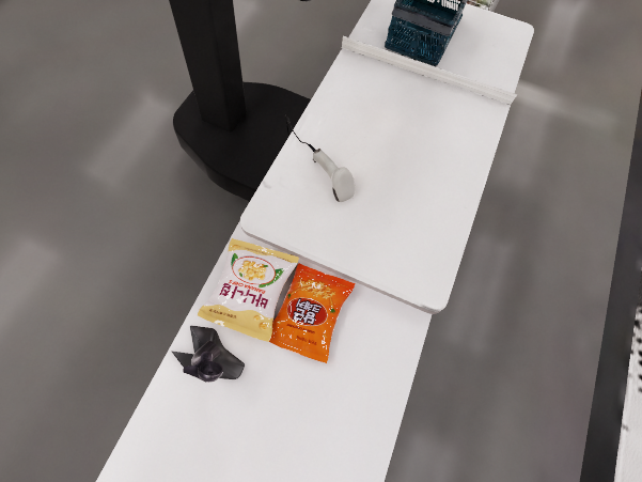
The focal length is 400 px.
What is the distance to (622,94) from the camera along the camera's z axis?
95.27 inches

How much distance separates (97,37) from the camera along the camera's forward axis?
7.832 ft

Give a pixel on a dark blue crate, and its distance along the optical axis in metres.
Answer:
[426, 25], 1.277 metres

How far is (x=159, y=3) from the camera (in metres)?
2.533

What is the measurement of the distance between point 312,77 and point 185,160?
889mm

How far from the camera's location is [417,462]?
157.3 cm

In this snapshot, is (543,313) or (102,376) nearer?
(102,376)

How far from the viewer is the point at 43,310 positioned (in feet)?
5.672

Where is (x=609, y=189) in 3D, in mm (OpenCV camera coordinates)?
(1518, -270, 2137)

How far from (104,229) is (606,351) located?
2341mm

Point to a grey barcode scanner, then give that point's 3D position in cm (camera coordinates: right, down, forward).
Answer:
(340,188), at (5.3, -14.4, 111.3)

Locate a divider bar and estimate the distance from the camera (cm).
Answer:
(481, 87), 132.9 cm

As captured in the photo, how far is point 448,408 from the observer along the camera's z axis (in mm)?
1658

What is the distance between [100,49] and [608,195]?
2938mm

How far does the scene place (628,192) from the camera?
2135 millimetres

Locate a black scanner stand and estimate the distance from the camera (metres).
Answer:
(199, 363), 0.876 metres

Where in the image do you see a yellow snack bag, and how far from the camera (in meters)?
(250, 295), 0.994 meters

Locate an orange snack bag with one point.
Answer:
(302, 332)

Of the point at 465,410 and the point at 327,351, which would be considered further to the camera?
the point at 465,410

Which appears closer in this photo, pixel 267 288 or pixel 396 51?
pixel 267 288

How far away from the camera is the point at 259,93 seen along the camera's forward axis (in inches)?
76.26

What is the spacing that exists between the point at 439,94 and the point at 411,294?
0.708m

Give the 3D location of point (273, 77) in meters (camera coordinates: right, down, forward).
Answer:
(-0.272, -0.948, 2.333)
